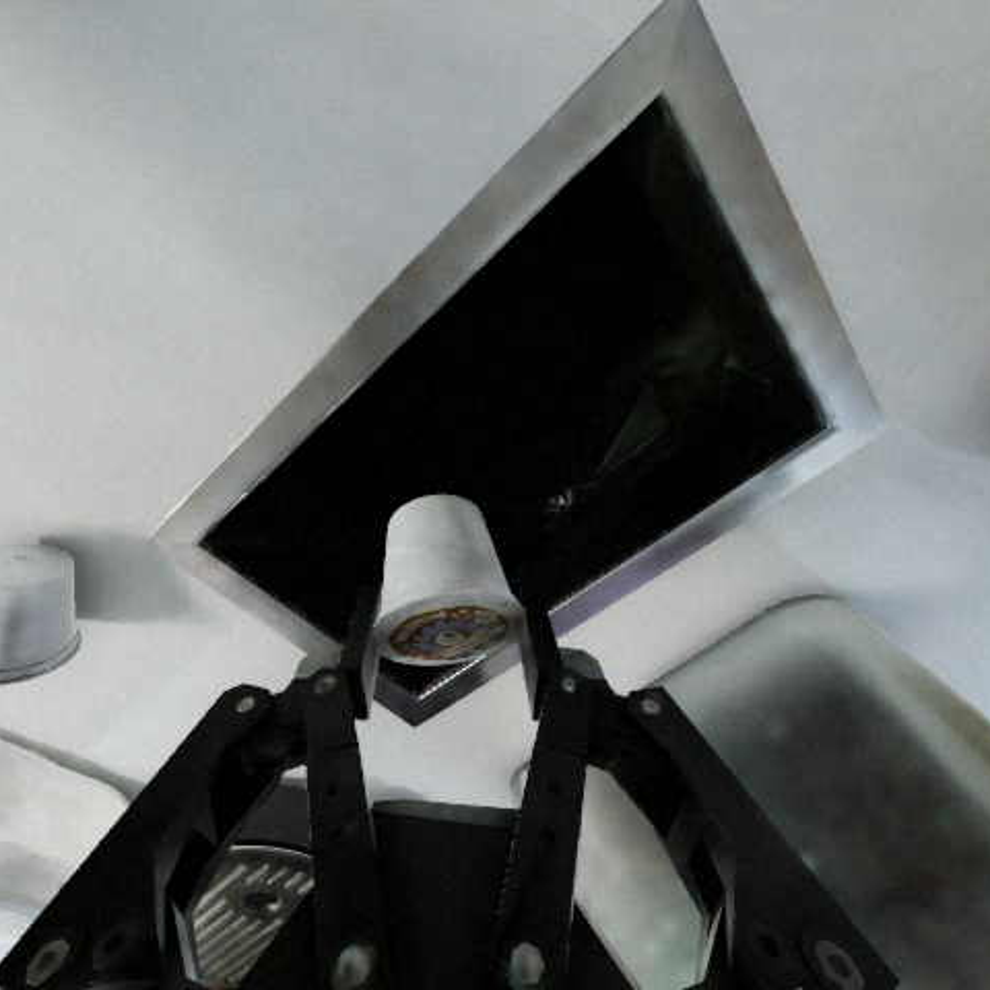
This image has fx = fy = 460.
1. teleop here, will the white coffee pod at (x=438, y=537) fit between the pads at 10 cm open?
Yes
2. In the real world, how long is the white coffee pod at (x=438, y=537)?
5.9 cm
